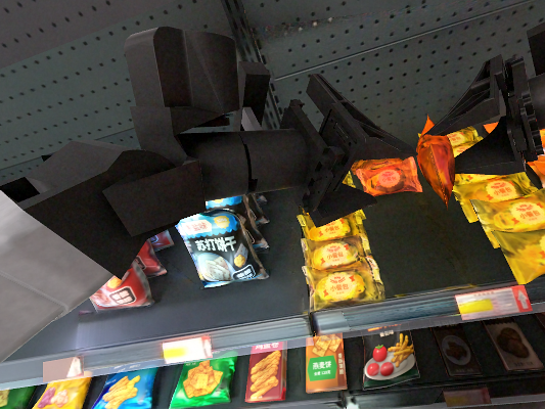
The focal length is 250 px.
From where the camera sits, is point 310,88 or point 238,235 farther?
point 238,235

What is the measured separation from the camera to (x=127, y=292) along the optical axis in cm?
49.4

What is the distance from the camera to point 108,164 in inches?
5.21

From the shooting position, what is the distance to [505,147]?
0.273 meters

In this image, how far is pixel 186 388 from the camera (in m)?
0.673

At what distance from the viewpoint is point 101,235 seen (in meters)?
0.135

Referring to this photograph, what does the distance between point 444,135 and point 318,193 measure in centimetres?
18.0

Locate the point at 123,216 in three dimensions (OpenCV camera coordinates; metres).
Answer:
(-0.077, 0.006, 0.136)

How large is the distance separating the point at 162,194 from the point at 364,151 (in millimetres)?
146

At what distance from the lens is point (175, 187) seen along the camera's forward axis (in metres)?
0.153

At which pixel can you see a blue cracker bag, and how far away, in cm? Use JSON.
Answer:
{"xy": [217, 259], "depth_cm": 43.1}

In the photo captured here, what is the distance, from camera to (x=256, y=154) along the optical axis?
20.3 cm

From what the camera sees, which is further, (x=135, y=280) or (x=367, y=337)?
(x=367, y=337)

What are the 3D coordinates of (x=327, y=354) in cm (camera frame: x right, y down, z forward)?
(14.1, 37.6, 61.4)

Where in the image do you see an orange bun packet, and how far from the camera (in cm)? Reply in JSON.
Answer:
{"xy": [440, 160], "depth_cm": 25.2}

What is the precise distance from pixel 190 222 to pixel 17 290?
1.034 feet

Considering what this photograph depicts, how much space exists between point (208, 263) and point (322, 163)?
315 millimetres

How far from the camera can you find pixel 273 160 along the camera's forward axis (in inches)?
8.18

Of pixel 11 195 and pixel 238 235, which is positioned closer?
pixel 11 195
